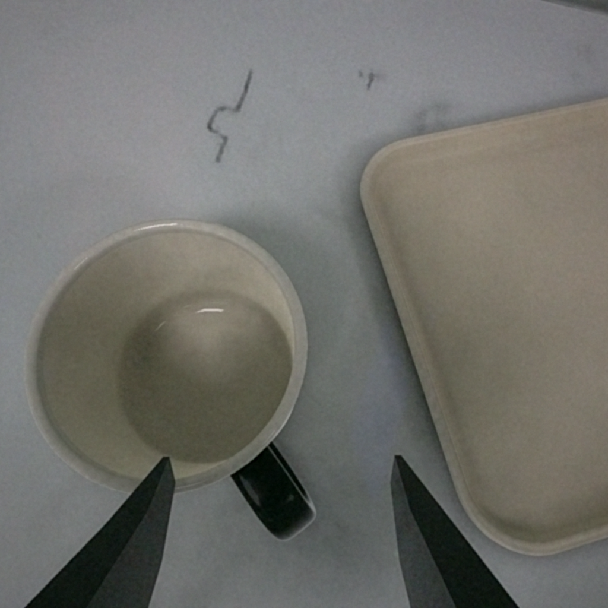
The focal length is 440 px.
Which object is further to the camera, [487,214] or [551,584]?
[487,214]

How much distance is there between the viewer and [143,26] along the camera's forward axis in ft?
0.957

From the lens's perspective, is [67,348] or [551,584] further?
[551,584]

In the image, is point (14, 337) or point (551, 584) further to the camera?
point (14, 337)

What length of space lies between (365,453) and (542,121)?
0.220 meters

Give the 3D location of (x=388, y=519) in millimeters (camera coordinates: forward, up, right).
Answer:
(210, -104, 41)

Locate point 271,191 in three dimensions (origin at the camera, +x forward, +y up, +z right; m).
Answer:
(0.259, 0.067, -0.019)

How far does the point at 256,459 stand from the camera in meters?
0.148

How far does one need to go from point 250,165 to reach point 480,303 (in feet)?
0.511

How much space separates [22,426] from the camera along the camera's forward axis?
0.716 ft

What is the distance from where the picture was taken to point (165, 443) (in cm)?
21.0

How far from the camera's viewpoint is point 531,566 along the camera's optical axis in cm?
20.6

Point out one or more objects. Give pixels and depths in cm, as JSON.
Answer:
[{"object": "cream mug", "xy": [123, 320], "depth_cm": 20.2}]

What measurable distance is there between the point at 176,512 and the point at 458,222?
8.44 inches

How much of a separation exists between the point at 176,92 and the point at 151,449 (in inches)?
8.46

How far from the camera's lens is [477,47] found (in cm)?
29.3

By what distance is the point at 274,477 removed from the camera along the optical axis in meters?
0.148

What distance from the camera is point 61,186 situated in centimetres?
25.7
